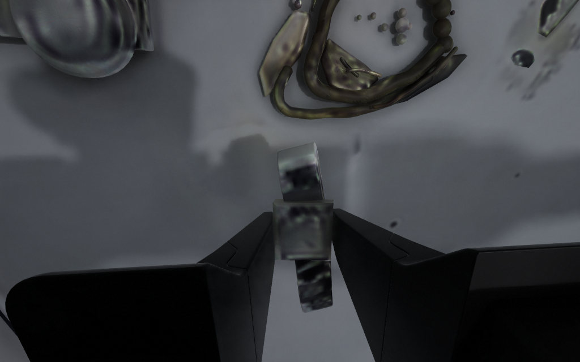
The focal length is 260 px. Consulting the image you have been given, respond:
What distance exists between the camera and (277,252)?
108mm

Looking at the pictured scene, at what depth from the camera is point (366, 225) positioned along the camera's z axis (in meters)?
0.085

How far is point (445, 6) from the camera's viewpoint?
12.0 centimetres

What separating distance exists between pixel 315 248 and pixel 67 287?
0.269 ft

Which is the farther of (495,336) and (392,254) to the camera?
(392,254)

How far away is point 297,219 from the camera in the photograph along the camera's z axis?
100 mm

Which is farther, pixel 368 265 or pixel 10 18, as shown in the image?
pixel 10 18

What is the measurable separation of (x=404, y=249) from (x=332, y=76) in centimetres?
9.6

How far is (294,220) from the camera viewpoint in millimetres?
100

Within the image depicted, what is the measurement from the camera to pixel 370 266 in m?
0.072

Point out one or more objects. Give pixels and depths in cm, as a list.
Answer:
- silver wristwatch (294, 228): 10.2 cm
- brown beaded bracelet (348, 82): 13.2 cm

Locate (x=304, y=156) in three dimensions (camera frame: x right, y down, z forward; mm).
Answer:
(5, -9, 95)

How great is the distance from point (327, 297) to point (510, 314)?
3.44 inches

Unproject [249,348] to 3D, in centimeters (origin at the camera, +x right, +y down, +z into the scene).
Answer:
(-1.0, 4.0, 6.1)

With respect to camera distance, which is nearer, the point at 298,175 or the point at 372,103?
the point at 298,175

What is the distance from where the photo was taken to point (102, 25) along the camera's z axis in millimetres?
105

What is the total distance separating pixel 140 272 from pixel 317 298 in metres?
0.096

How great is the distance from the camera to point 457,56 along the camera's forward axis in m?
0.132
